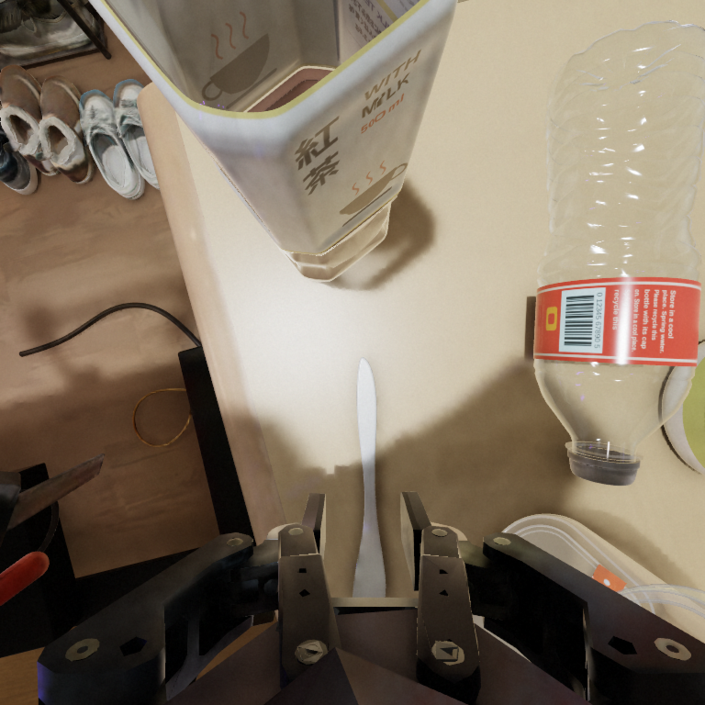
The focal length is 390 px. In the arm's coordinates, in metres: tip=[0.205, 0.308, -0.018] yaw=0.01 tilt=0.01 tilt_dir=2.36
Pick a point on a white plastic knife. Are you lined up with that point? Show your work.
White plastic knife: pixel (372, 553)
Where the gripper would land: (361, 475)
Gap right in the picture: about 0.006 m
Gap up in the picture: about -0.044 m
Picture right, in the arm's axes = (cos(yaw), sin(yaw)) = (cos(0.01), sin(0.01)) = (1.000, 0.010)
Picture up, in the arm's axes = (-sin(yaw), cos(yaw)) = (-0.010, 1.000)
Move = gap right * picture right + gap up * picture up = 0.006 * (1.000, 0.010) + (-0.044) * (-0.010, 1.000) = (0.006, -0.044) m
Target = tip + move = (0.205, 0.308) + (0.006, -0.044) = (0.211, 0.264) m
Distance to move = sqrt(0.006^2 + (-0.044)^2) = 0.044 m
Lined up (within 0.02 m)? 0.044 >= 0.02, so no
